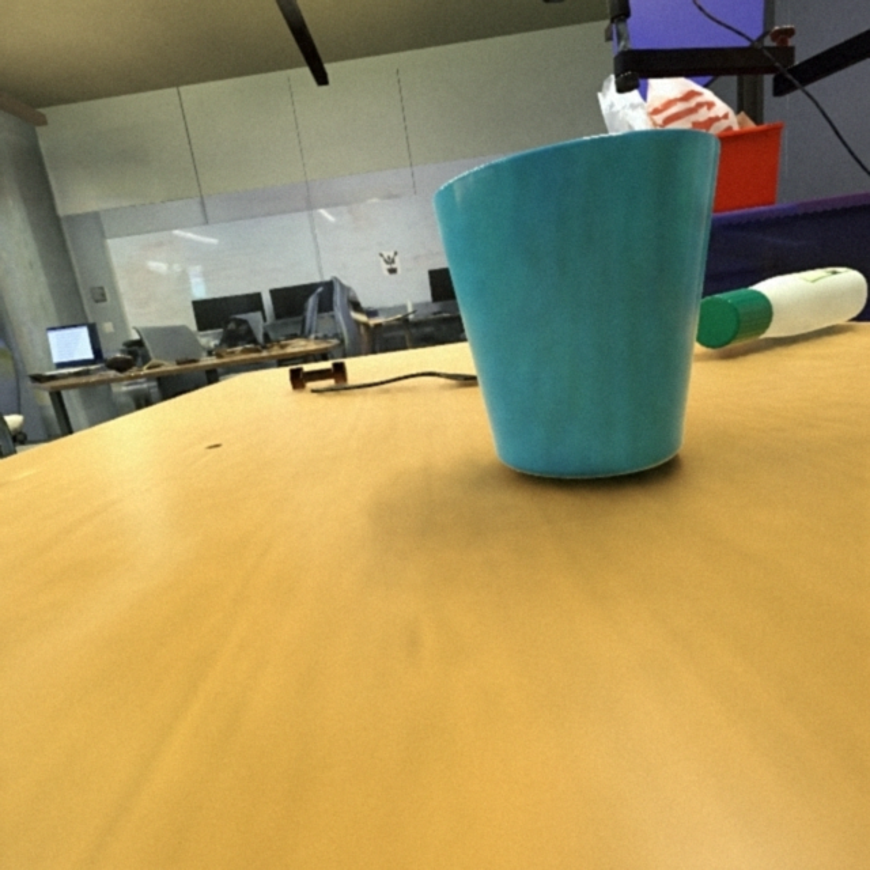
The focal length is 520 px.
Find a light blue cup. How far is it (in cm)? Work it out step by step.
Position in the image: (575, 216)
Opposite edges: (569, 141), (642, 470)
Size in the image = √((642 − 569)² + (470 − 141)²) = 337 px
Actual size ≈ 8.3 cm
Depth = focal length × actual size / size in the image = 520 × 8.3 / 337 = 12.8 cm
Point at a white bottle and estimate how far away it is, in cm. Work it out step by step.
Position in the image: (798, 311)
Opposite edges: (805, 272), (815, 328)
Size in the image = √((815 − 805)² + (328 − 272)²) = 57 px
Actual size ≈ 3.9 cm
Depth = focal length × actual size / size in the image = 520 × 3.9 / 57 = 35.6 cm
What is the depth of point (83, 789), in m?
0.067
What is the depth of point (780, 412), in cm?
19.0
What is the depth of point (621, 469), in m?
0.140
